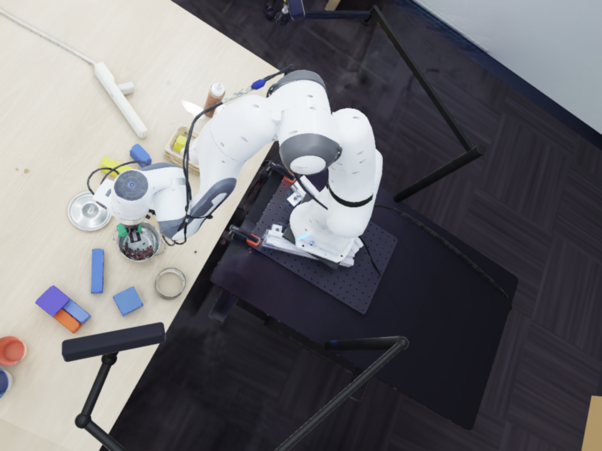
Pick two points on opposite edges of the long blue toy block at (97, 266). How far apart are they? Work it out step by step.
True size ≈ 12.8 cm
Edge pixels: (96, 293), (98, 248)
Size in the image = √((98 − 96)² + (293 − 248)²) = 45 px
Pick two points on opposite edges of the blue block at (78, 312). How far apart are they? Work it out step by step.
True size ≈ 7.2 cm
Edge pixels: (67, 304), (87, 320)
Size in the image = √((87 − 67)² + (320 − 304)²) = 26 px
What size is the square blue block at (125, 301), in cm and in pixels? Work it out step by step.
True size ≈ 6.3 cm
Edge pixels: (117, 306), (138, 296)
Size in the image = √((138 − 117)² + (306 − 296)²) = 23 px
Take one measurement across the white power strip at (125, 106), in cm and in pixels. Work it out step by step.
True size ≈ 26.9 cm
Edge pixels: (96, 64), (146, 136)
Size in the image = √((146 − 96)² + (136 − 64)²) = 88 px
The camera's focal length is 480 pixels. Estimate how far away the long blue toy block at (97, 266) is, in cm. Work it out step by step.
Distance = focal length × true size ÷ size in the image = 480 × 12.8 ÷ 45 = 136.5 cm
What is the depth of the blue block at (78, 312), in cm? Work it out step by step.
Distance = focal length × true size ÷ size in the image = 480 × 7.2 ÷ 26 = 132.9 cm
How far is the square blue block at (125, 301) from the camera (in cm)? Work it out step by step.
Distance = focal length × true size ÷ size in the image = 480 × 6.3 ÷ 23 = 131.5 cm
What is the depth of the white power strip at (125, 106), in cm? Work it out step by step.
Distance = focal length × true size ÷ size in the image = 480 × 26.9 ÷ 88 = 146.7 cm
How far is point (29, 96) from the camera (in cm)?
144.6
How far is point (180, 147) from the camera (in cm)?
152.3
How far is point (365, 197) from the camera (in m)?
1.122
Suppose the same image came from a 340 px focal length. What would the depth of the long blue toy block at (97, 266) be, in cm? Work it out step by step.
Distance = focal length × true size ÷ size in the image = 340 × 12.8 ÷ 45 = 96.7 cm
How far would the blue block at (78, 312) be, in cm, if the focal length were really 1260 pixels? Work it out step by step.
Distance = focal length × true size ÷ size in the image = 1260 × 7.2 ÷ 26 = 348.9 cm
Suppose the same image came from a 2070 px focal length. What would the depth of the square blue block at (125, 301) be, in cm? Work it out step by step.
Distance = focal length × true size ÷ size in the image = 2070 × 6.3 ÷ 23 = 567.0 cm
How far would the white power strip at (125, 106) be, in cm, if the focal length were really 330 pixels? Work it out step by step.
Distance = focal length × true size ÷ size in the image = 330 × 26.9 ÷ 88 = 100.9 cm
